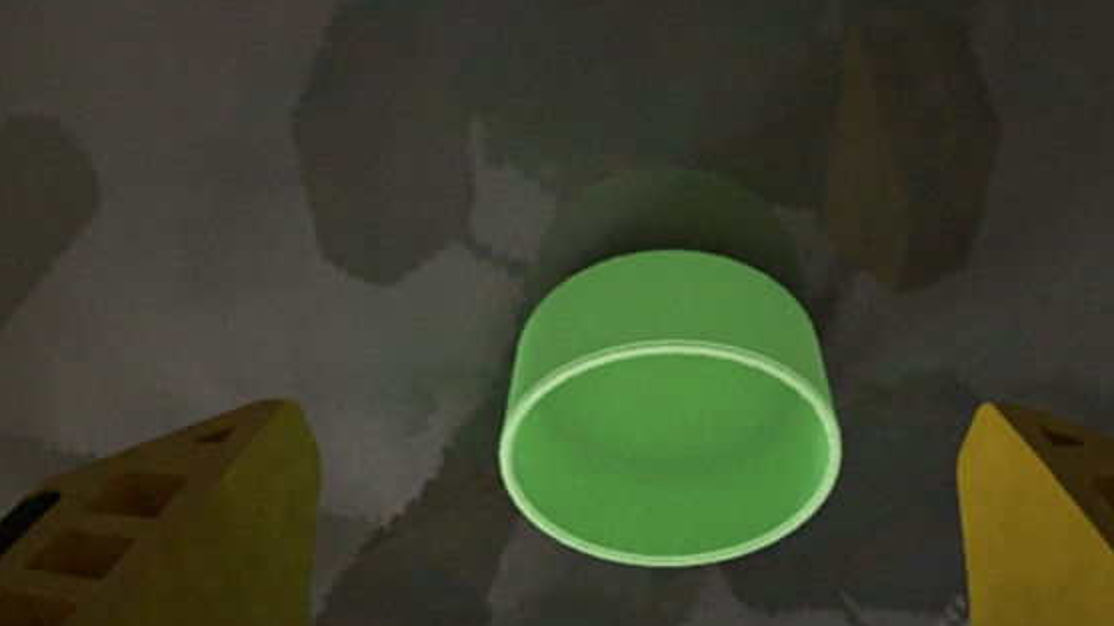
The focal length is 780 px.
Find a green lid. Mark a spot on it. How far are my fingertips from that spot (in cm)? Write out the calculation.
Where the fingertips would meet: pixel (639, 441), depth ≈ 10.2 cm
Green lid: pixel (667, 383), depth ≈ 11.9 cm
Ahead = object depth - fingertip depth = 11.9 - 10.2 = 1.7 cm
Right of the fingertips ≈ 0.4 cm
Down from the fingertips ≈ -0.7 cm
Distance = √(ahead² + right² + down²) = √(1.7² + 0.4² + (-0.7)²) = 1.9 cm
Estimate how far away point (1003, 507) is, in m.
0.089
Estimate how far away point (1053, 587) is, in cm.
7.4
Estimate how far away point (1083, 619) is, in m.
0.067
